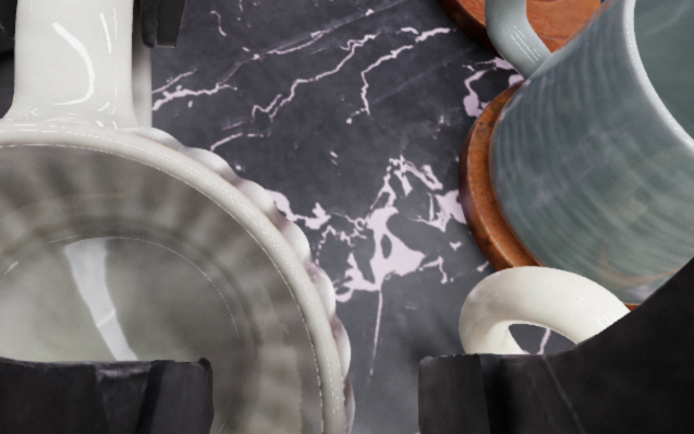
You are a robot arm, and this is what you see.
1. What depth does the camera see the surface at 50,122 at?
Around 8.5 centimetres
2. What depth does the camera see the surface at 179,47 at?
Around 25.3 centimetres
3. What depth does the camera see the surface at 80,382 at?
Around 6.5 centimetres
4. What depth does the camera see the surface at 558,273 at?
Around 16.2 centimetres
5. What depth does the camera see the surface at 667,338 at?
Around 3.8 centimetres
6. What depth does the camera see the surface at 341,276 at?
Around 23.2 centimetres
